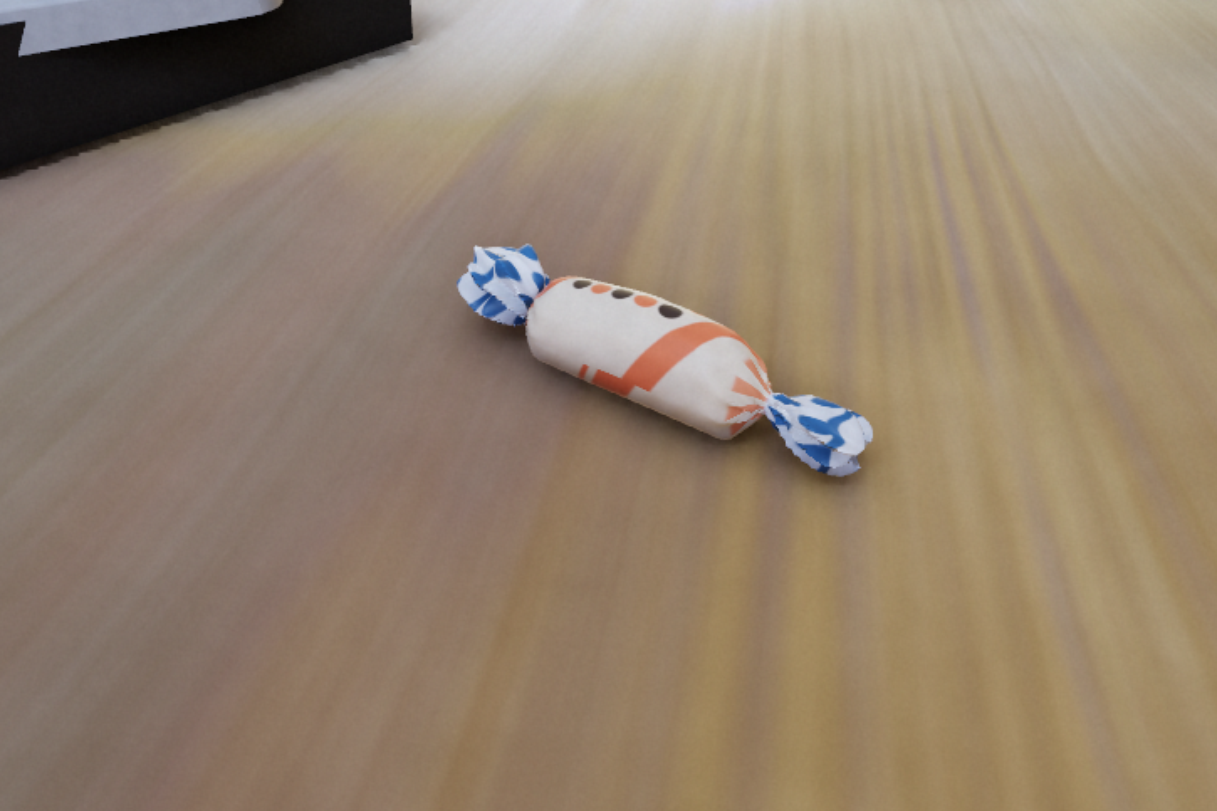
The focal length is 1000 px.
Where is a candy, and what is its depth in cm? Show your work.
Position in the image: (657, 340)
Endpoints: (467, 272), (867, 444)
Size in the image = sqrt((867 - 467)**2 + (444 - 272)**2) = 435 px
Real size ~ 6.7 cm
Distance from the camera = focal length * real size / size in the image = 1000 * 6.7 / 435 = 15.4 cm
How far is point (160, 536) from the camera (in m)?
0.12
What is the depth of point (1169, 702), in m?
0.11
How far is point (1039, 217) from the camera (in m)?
0.22
